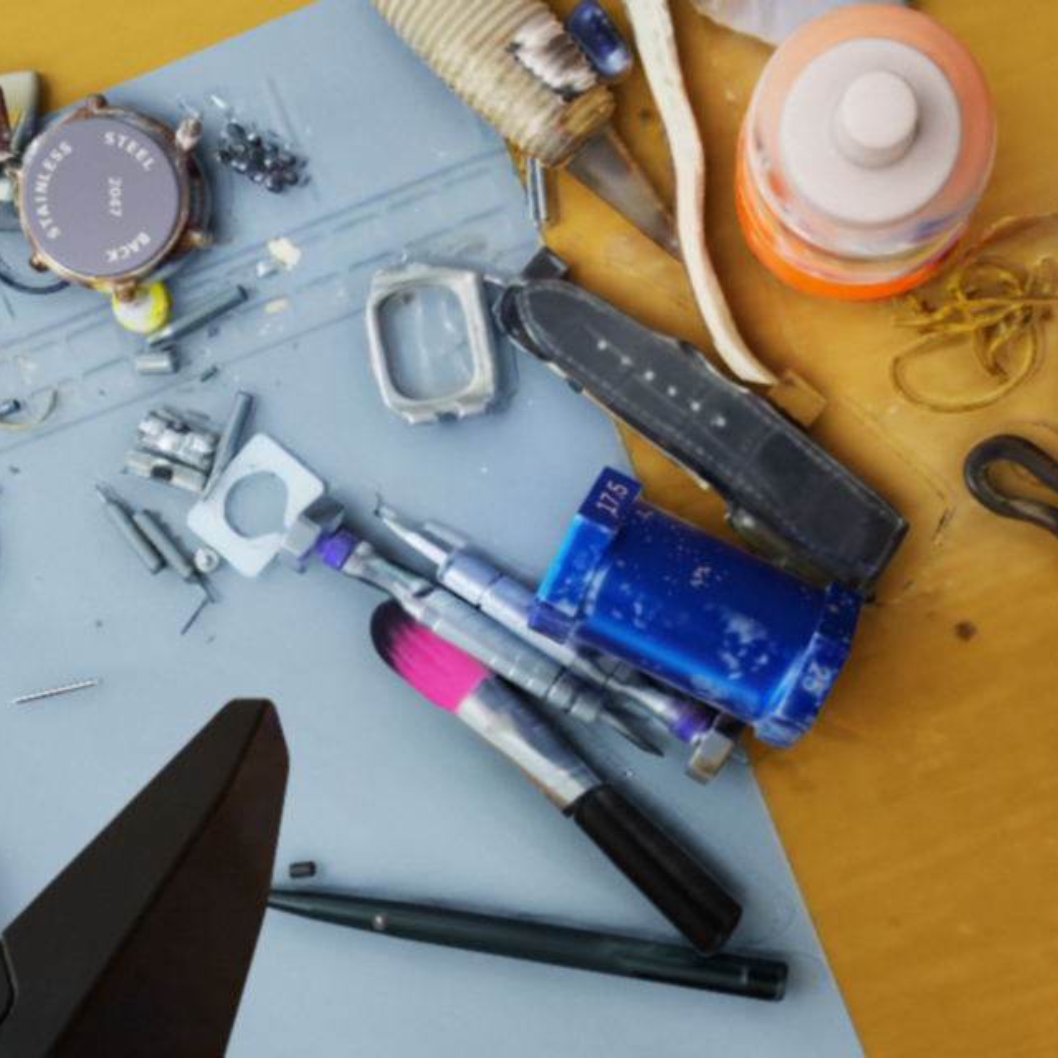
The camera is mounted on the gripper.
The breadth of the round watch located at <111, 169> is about 5 centimeters.
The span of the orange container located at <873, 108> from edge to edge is 5 centimeters.
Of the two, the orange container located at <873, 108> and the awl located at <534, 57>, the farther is the awl.
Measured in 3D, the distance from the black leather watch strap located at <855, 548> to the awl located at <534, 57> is 14 centimeters.
